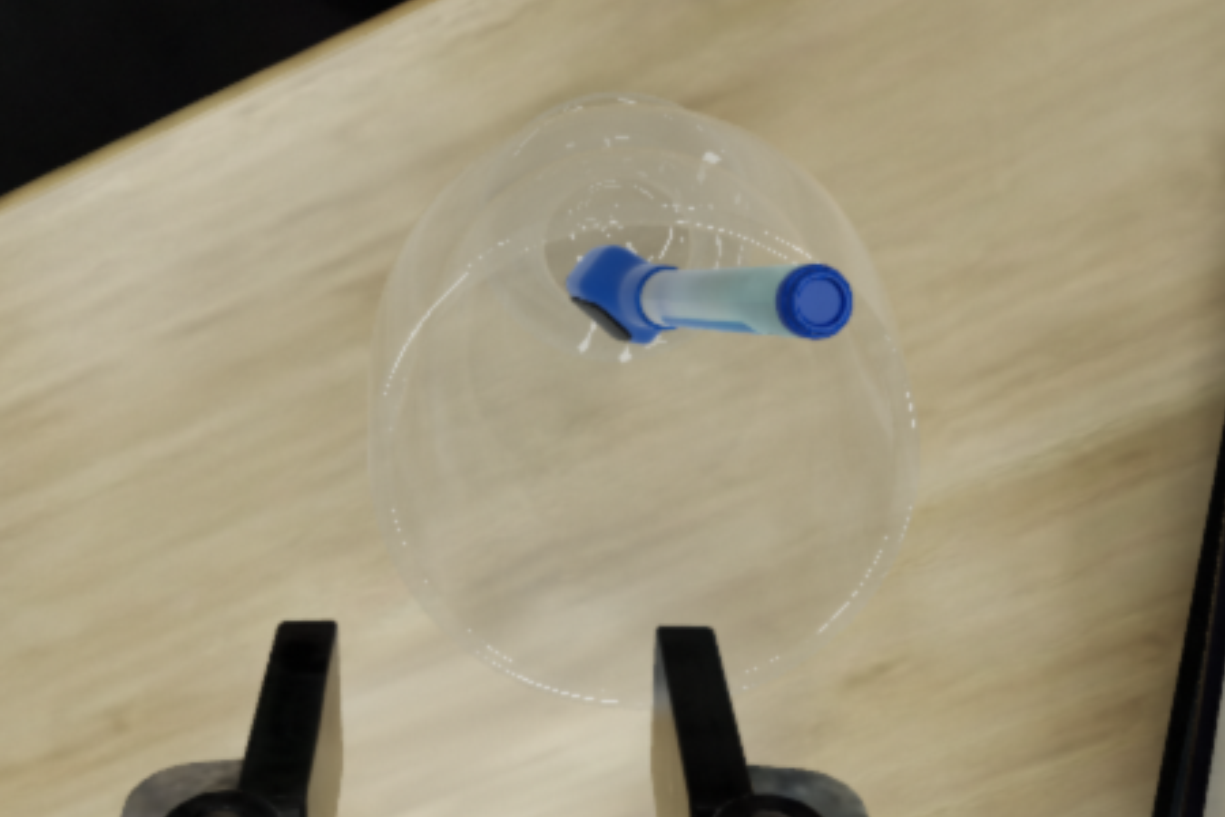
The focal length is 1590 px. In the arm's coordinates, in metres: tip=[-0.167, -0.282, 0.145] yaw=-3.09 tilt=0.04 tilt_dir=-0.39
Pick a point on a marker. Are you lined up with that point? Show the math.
Marker: pixel (823, 306)
Going straight down, the gripper lands at: (522, 360)
Error right in the image ≈ 0.040 m
Error up in the image ≈ 0.043 m
Image right, in the arm's axes = (cos(yaw), sin(yaw)) = (cos(-3.09), sin(-3.09)) = (-0.999, -0.052)
Image up, in the arm's axes = (-sin(yaw), cos(yaw)) = (0.052, -0.999)
Move = error right × image right + error up × image up = 0.040 × (-0.999, -0.052) + 0.043 × (0.052, -0.999) = (-0.038, -0.045) m
Goal = tip + move = (-0.167, -0.282) + (-0.038, -0.045) = (-0.205, -0.327) m
Length of the move = √((-0.038)² + (-0.045)²) = 0.059 m
Lined up (within 0.02 m)? 0.059 ≥ 0.02, so no
